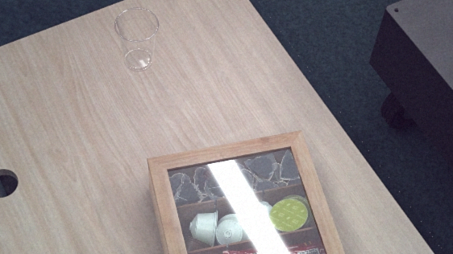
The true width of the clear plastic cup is 0.06m.
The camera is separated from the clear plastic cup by 1.41m.
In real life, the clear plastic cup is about 0.11m long.
